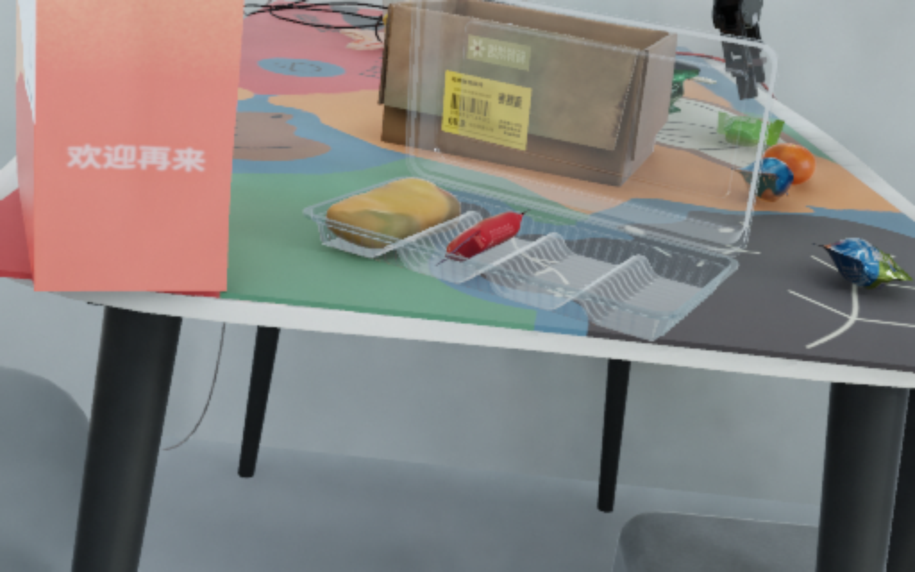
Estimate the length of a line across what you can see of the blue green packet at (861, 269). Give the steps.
Real size ≈ 2.4 cm
Endpoints: (853, 284), (875, 247)
Size in the image = sqrt((875 - 853)^2 + (284 - 247)^2) = 43 px
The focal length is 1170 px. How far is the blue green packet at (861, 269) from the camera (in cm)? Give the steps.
Distance = focal length * real size / size in the image = 1170 * 2.4 / 43 = 65.3 cm
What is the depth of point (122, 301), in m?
0.567
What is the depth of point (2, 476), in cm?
87.1
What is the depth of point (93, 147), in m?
0.524
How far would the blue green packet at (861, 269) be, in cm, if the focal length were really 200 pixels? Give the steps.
Distance = focal length * real size / size in the image = 200 * 2.4 / 43 = 11.2 cm
